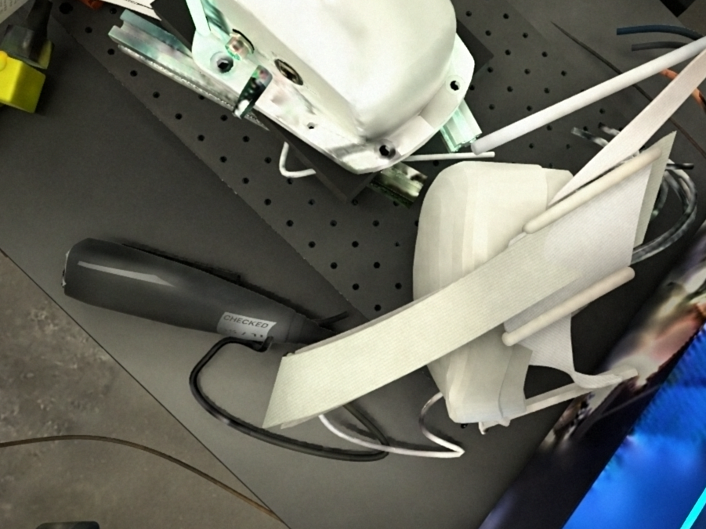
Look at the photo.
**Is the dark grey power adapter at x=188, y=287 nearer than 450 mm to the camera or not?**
Yes

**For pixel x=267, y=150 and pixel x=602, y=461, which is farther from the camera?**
Pixel x=267, y=150, by depth.

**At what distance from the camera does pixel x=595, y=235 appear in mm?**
I'd estimate 301 mm.

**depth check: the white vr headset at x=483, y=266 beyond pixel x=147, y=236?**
No

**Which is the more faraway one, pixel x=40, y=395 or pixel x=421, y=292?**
Pixel x=40, y=395 is the farther one.

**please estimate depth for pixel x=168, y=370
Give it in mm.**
Roughly 392 mm from the viewpoint.

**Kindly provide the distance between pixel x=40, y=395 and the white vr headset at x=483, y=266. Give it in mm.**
Around 1148 mm, point to point.

